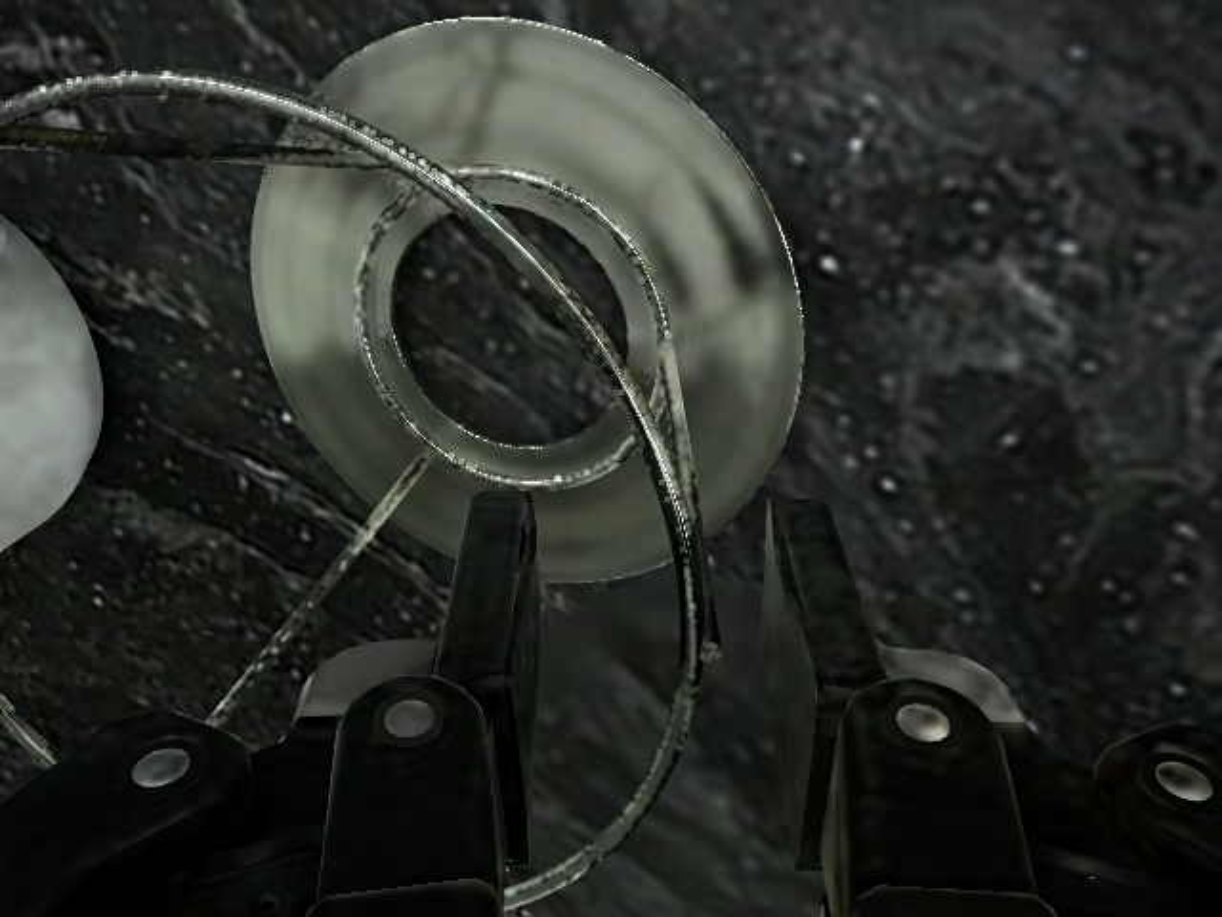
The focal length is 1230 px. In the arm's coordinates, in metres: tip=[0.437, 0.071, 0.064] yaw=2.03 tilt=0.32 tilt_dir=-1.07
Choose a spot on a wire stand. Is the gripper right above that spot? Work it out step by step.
Wire stand: pixel (695, 398)
Going straight down, the gripper lands at: (760, 370)
Gap right in the image: about -0.010 m
Gap up in the image: about -0.006 m
Image right, in the arm's axes = (cos(yaw), sin(yaw)) = (cos(2.03), sin(2.03)) = (-0.443, 0.896)
Image up, in the arm's axes = (-sin(yaw), cos(yaw)) = (-0.896, -0.443)
Move = gap right * image right + gap up * image up = -0.010 * (-0.443, 0.896) + (-0.006) * (-0.896, -0.443) = (0.010, -0.006) m
Goal = tip + move = (0.437, 0.071) + (0.010, -0.006) = (0.447, 0.065) m
Length of the move = sqrt(0.010^2 + (-0.006)^2) = 0.012 m
Lined up (within 0.02 m)? 0.012 < 0.02, so yes
